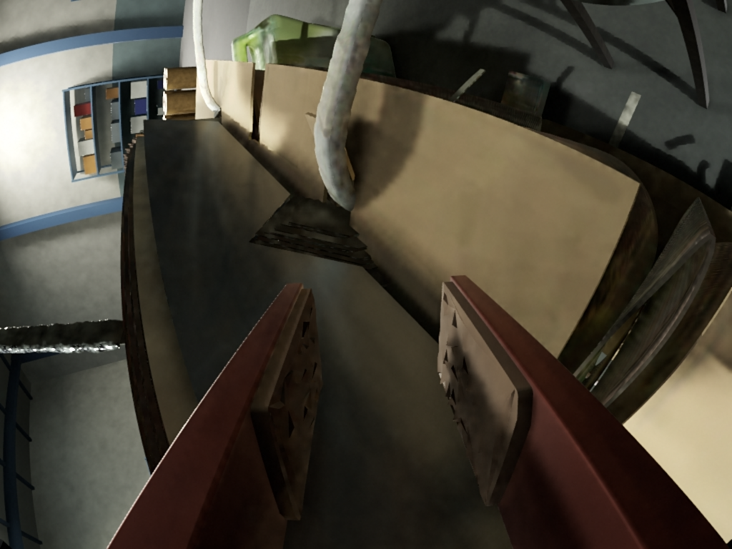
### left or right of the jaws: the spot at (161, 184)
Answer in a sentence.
To center on the spot at (161, 184), the arm must translate left.

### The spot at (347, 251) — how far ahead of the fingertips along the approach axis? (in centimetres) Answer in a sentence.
Counting only the direction the gripper points, the spot at (347, 251) is ahead of the jaw tips by 7.4 centimetres.

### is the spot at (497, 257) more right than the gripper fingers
Yes.

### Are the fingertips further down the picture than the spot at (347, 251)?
Yes.

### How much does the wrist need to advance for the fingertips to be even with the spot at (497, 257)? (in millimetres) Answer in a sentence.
Along the gripper's pointing direction, the spot at (497, 257) lies ahead of the fingertips by 23 millimetres.

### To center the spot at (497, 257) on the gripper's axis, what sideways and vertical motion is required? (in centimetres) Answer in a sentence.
To center the spot at (497, 257) on the tool axis, the gripper moves 3.5 centimetres to the right and 1.0 centimetres up.

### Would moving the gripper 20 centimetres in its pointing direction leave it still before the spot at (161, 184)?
No.

